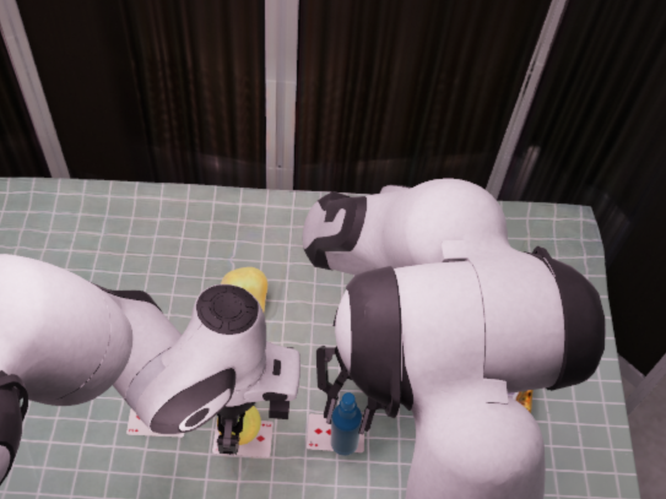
Which object has the greater depth, the surface at (610, 172) or the blue bottle near (342, 434)? Answer in JSON.
=> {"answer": "surface at (610, 172)"}
Compare the surface at (388, 20) with the surface at (586, 188): which one is closer to the camera? Answer in JSON.
=> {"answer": "surface at (388, 20)"}
What's nearer the camera in this picture, the surface at (69, 368) or the surface at (286, 118)? Answer in JSON.
=> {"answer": "surface at (69, 368)"}
What's the camera's distance to the surface at (550, 215) (feet)? Answer in JSON.
=> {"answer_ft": 5.0}
Determine the distance from the blue bottle near (342, 434) to the surface at (69, 368). (in feet) Answer in JSON.
=> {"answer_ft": 1.9}
